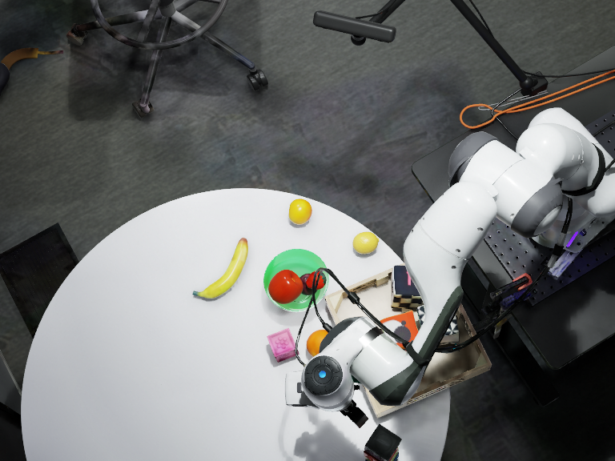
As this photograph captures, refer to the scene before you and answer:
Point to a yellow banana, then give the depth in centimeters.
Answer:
[227, 282], 241.7 centimeters

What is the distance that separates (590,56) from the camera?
341.0 cm

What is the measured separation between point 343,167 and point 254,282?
0.99 m

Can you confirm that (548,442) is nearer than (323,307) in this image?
No

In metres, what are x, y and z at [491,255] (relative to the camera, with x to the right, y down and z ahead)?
(0.434, 0.060, 2.393)

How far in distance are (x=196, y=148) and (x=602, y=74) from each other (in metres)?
1.42

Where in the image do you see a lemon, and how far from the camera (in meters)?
[371, 243], 2.409 meters

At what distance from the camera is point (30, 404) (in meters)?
2.39

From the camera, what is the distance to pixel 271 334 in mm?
2342

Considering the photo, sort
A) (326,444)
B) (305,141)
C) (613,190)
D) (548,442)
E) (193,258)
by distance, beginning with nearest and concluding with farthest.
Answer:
1. (613,190)
2. (326,444)
3. (193,258)
4. (548,442)
5. (305,141)

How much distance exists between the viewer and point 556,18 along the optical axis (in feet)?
11.39

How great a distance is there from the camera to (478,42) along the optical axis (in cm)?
346.5

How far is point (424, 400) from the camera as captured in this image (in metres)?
2.32

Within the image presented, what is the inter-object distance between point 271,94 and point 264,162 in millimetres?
254

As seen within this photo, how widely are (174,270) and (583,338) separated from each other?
97.7 cm

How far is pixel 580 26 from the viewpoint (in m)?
3.45

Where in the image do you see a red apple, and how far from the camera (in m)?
(279, 286), 2.333 m

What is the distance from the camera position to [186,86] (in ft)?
11.49

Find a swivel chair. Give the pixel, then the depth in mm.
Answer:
(141, 106), 3383 mm

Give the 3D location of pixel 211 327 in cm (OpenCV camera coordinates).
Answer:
(-23.0, 23.2, 241.7)

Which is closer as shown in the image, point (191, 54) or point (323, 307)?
point (323, 307)
